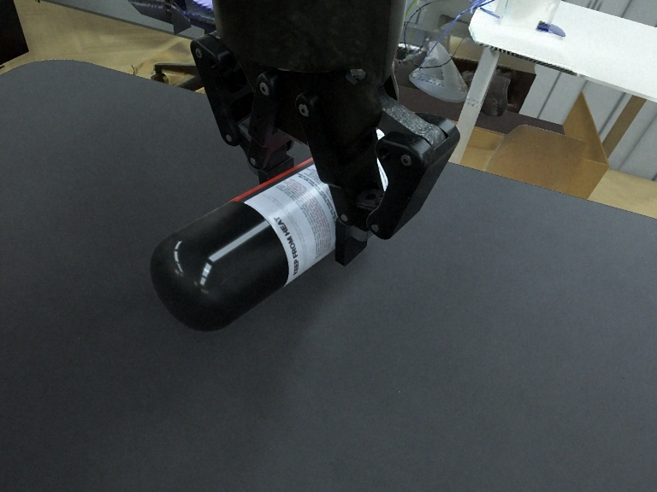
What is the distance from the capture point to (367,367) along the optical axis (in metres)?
0.272

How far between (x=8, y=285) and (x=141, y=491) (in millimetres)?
155

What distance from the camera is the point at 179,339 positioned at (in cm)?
26.7

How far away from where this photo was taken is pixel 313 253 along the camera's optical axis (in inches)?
9.34

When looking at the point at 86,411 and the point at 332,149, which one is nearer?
the point at 332,149

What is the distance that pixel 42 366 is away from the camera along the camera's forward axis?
243mm

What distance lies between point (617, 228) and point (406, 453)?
1.013 ft

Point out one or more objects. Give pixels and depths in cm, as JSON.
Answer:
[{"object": "black can lid", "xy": [208, 294], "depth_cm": 19.6}]

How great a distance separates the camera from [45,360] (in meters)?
0.246

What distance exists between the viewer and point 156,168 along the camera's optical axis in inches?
14.98

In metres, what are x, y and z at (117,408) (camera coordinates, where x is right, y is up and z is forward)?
(-0.107, -0.083, 0.233)

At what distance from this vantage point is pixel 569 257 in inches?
14.76

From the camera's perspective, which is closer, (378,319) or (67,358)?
(67,358)

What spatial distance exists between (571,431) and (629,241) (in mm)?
220

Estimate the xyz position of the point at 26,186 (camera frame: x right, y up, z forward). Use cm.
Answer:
(-22.5, 4.4, 34.2)

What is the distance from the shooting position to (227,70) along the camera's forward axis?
0.225 m

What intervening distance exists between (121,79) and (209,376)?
0.369m

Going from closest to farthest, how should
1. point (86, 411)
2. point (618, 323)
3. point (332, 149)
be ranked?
point (332, 149), point (86, 411), point (618, 323)
